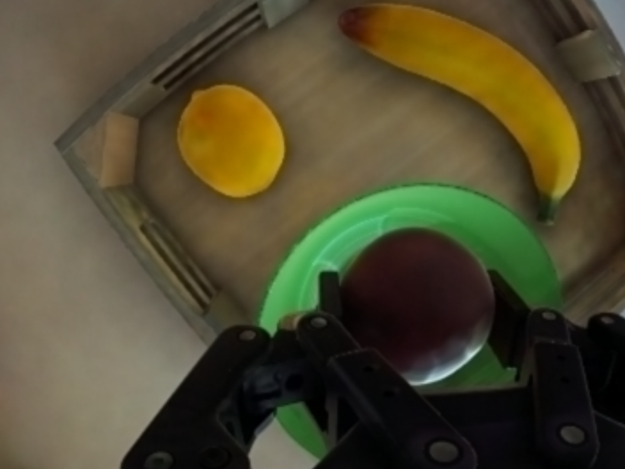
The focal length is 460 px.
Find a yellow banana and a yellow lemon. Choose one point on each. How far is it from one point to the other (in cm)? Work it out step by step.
Yellow banana: pixel (448, 61), depth ≈ 22.4 cm
Yellow lemon: pixel (224, 123), depth ≈ 20.6 cm
Difference in the image plane ≈ 12.2 cm
Depth difference = 22.4 − 20.6 = 1.8 cm
Straight-line distance = √(difference in the image plane² + depth difference²) = √(12.2² + 1.8²) = 12.3 cm
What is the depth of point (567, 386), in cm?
8.4
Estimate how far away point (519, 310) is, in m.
0.131
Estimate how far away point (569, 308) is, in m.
0.288
